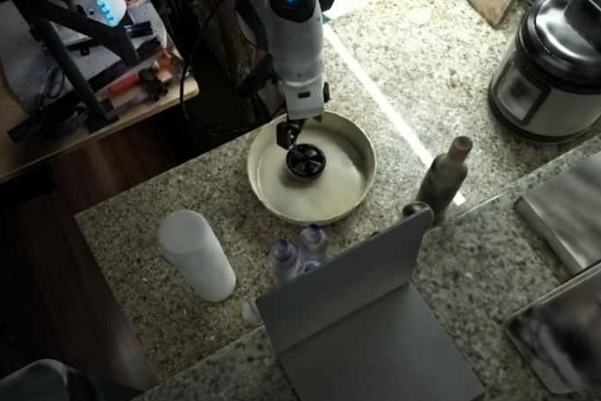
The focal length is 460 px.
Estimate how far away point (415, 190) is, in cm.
104.6
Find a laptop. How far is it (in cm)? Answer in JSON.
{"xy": [354, 372], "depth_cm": 79.0}
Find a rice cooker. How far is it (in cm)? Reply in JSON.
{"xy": [533, 99], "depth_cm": 96.2}
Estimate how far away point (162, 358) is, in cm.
95.4
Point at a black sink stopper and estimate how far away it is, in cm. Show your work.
Position in the image: (317, 164)
Opposite edges: (286, 162), (326, 162)
Apparent size = 326 - 286 = 40 px
True size ~ 9.1 cm
Distance = focal length * true size / apparent size = 460 * 9.1 / 40 = 104.7 cm
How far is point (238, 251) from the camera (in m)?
1.026
